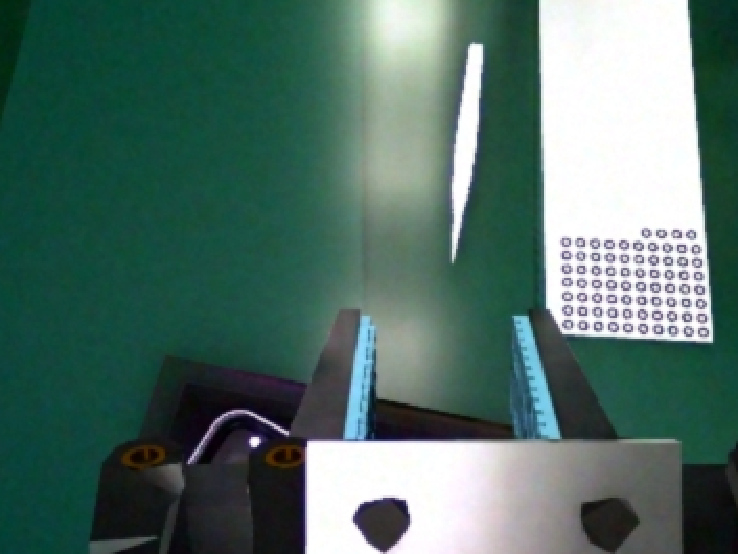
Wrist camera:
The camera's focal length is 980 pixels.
depth from camera for the surface at [617, 44]
A: 48.9 centimeters
B: 103.7 centimeters
A: 48.9 centimeters
depth from camera for the surface at [318, 368]
A: 33.4 centimeters
B: 17.7 centimeters
C: 9.4 centimeters
B: 17.7 centimeters
depth from camera for the surface at [387, 450]
A: 4.7 centimeters
B: 7.0 centimeters
B: 7.0 centimeters
depth from camera for the surface at [471, 168]
A: 45.5 centimeters
B: 25.3 centimeters
A: 45.5 centimeters
depth from camera for the surface at [624, 168]
A: 86.9 centimeters
B: 45.9 centimeters
B: 45.9 centimeters
depth from camera for the surface at [17, 36]
A: 33.9 centimeters
B: 50.4 centimeters
B: 50.4 centimeters
Find the depth of the surface at [333, 419].
A: 32.4 centimeters
B: 16.0 centimeters
C: 65.8 centimeters
B: 16.0 centimeters
